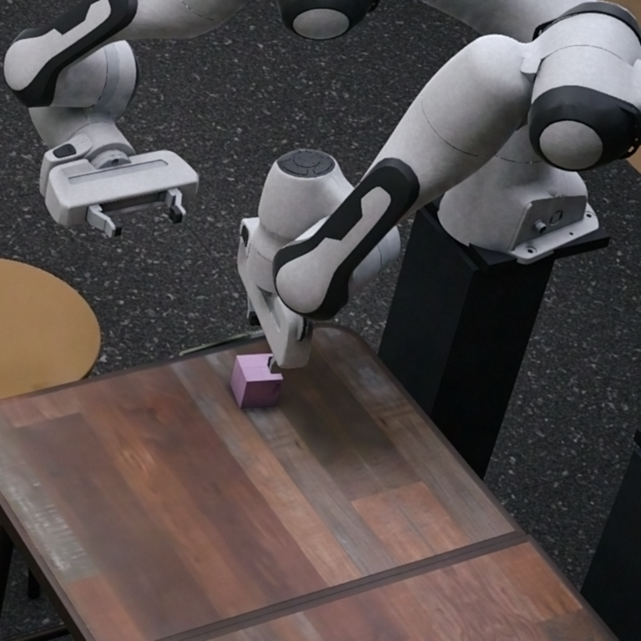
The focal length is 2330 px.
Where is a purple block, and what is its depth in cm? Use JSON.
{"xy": [254, 384], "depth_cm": 298.7}
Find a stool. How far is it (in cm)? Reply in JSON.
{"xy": [18, 343], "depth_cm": 340.7}
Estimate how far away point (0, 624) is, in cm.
358.1
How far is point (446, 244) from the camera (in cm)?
312.5
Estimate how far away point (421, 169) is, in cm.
260.2
